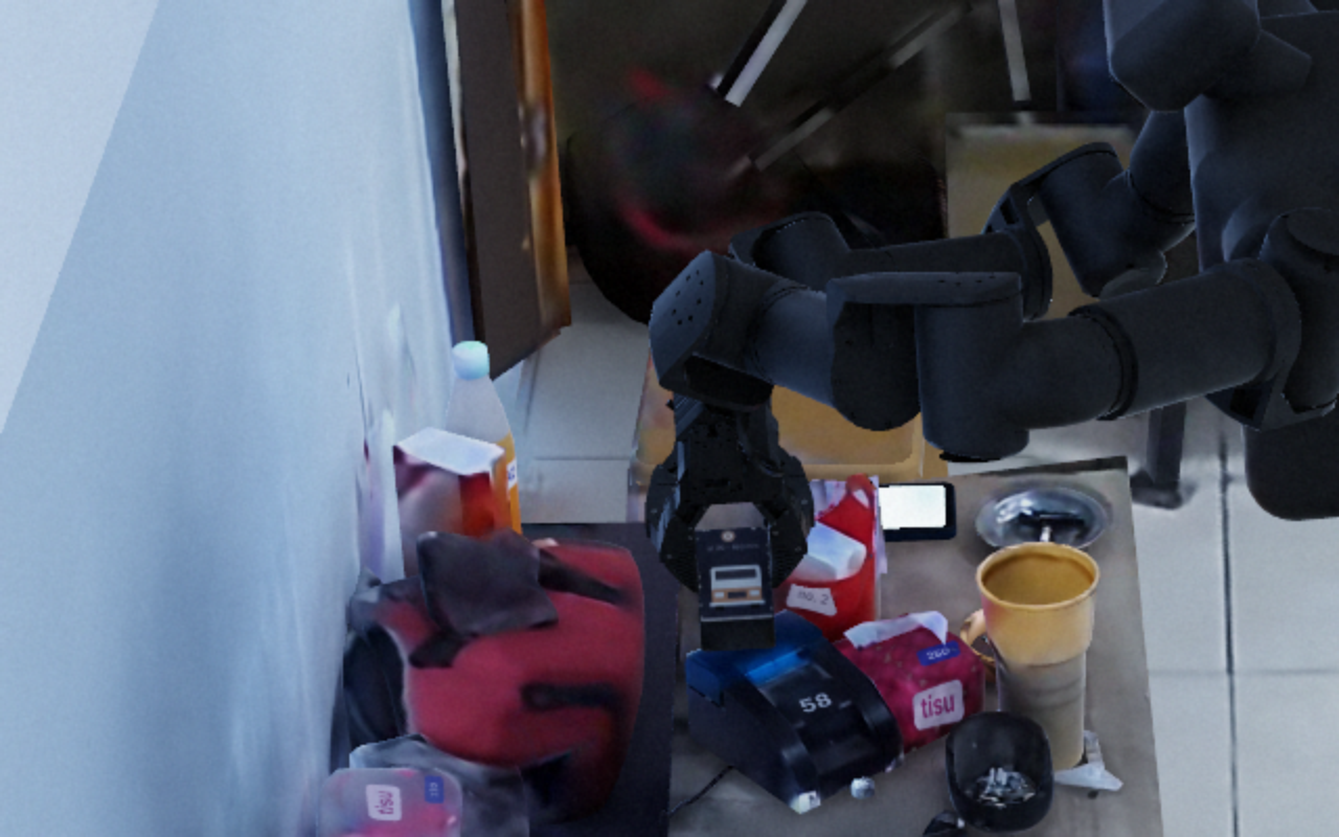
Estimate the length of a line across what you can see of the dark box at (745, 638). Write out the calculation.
Physical span ≈ 6.0 cm
Opposite edges: (700, 641), (776, 636)
Span in the image = √((776 - 700)² + (641 - 636)²) = 76 px
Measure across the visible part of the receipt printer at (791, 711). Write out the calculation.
Physical span ≈ 14.5 cm
Opposite edges: (710, 751), (865, 675)
Span in the image = √((865 - 710)² + (751 - 675)²) = 173 px
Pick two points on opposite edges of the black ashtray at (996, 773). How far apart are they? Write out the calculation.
Physical span ≈ 8.8 cm
Opposite edges: (945, 773), (1053, 773)
Span in the image = 1053 - 945 = 108 px
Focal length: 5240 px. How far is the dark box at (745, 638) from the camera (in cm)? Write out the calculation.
Depth = focal length × physical span / span in the image = 5240 × 6.0 / 76 = 413.7 cm
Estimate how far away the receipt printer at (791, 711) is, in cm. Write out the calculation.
Depth = focal length × physical span / span in the image = 5240 × 14.5 / 173 = 439.2 cm
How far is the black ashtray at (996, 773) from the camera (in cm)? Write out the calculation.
Depth = focal length × physical span / span in the image = 5240 × 8.8 / 108 = 427.0 cm
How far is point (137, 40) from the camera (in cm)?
388.2
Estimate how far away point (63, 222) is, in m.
3.614
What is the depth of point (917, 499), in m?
4.605
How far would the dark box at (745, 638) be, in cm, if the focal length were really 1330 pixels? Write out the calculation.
Depth = focal length × physical span / span in the image = 1330 × 6.0 / 76 = 105.0 cm
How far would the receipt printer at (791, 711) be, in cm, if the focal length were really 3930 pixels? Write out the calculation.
Depth = focal length × physical span / span in the image = 3930 × 14.5 / 173 = 329.4 cm
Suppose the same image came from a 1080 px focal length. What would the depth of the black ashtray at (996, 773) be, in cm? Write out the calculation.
Depth = focal length × physical span / span in the image = 1080 × 8.8 / 108 = 88.0 cm
